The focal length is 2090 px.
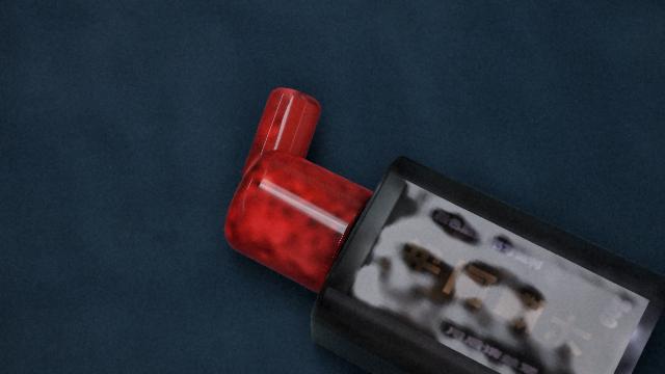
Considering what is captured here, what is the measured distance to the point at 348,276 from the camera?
1.510ft

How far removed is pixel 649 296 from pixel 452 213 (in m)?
0.047

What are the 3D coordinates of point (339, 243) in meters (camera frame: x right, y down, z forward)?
(0.002, 0.013, 0.465)

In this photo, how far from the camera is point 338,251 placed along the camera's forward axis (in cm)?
46.6

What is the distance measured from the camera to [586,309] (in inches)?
18.02

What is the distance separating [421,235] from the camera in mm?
463

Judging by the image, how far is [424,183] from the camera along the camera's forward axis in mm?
468

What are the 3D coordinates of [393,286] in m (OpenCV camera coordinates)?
(0.013, 0.022, 0.459)

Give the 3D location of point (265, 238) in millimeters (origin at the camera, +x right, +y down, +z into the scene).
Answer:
(-15, 12, 470)

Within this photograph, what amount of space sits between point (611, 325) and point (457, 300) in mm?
34

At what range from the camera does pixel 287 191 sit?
469mm

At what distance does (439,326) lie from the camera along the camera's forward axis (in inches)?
17.97

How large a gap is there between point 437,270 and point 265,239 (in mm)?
40

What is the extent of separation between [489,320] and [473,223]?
2.2cm

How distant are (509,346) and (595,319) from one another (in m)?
0.020

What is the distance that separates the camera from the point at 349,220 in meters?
0.466

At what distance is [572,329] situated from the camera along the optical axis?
17.96 inches

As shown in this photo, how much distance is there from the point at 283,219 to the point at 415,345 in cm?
4.2
